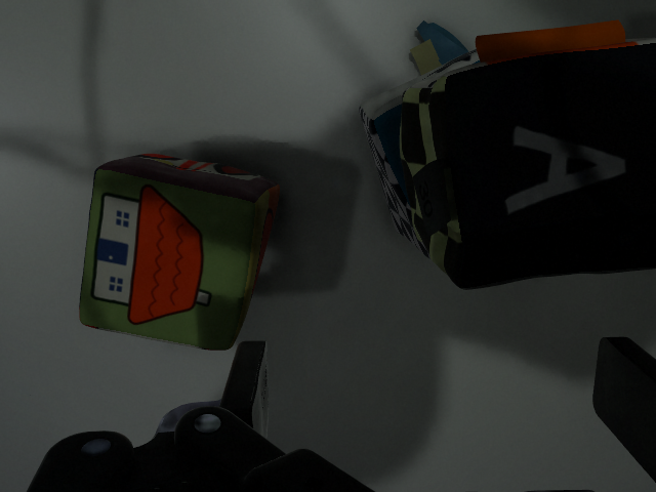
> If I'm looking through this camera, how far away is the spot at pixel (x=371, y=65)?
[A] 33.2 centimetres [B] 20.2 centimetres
[A] 33.2 centimetres
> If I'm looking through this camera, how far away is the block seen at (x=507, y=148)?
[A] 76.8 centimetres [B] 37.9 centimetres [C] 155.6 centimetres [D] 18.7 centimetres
[D] 18.7 centimetres
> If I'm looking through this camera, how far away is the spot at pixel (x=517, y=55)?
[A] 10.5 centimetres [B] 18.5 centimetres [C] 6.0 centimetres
[B] 18.5 centimetres
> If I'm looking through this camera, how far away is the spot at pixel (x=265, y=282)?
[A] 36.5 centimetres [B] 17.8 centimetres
[A] 36.5 centimetres
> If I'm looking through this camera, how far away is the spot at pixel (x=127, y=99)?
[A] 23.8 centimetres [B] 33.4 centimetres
[B] 33.4 centimetres
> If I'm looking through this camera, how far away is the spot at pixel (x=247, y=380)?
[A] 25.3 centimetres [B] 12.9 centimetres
[B] 12.9 centimetres
